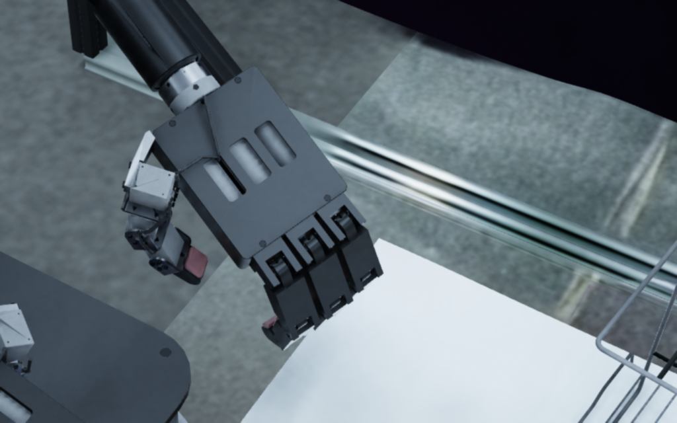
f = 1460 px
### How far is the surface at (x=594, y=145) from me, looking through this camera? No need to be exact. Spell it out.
two hundred fifty-two centimetres

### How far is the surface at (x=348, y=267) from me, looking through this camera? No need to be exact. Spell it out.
one hundred twenty-one centimetres

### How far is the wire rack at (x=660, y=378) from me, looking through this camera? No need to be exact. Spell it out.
one hundred nine centimetres

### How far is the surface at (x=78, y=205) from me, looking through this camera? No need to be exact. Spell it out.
two hundred thirty-seven centimetres

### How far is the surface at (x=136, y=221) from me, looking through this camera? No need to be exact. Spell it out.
one hundred twenty centimetres

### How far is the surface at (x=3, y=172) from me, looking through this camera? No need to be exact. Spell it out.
two hundred forty-one centimetres

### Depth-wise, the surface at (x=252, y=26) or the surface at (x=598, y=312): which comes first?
the surface at (x=598, y=312)

